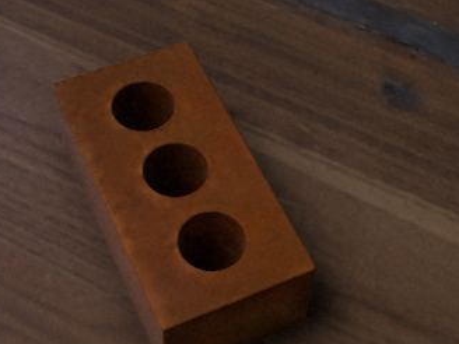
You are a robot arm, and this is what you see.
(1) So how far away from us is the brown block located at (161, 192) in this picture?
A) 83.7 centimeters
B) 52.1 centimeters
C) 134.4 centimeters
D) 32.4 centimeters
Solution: D
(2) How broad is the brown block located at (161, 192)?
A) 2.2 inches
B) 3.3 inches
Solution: A
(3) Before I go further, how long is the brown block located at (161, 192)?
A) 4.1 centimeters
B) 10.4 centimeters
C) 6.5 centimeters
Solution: B
